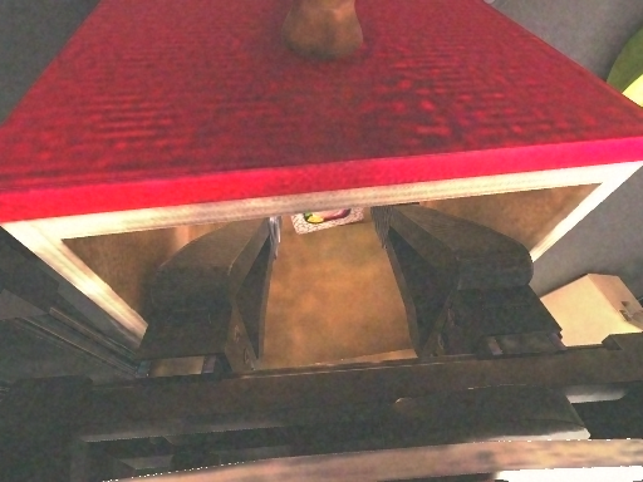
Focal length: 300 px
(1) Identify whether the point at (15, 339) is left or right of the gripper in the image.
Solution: Left.
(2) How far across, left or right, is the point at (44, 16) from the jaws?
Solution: Left 3.6 inches.
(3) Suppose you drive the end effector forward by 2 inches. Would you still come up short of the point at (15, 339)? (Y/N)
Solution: N.
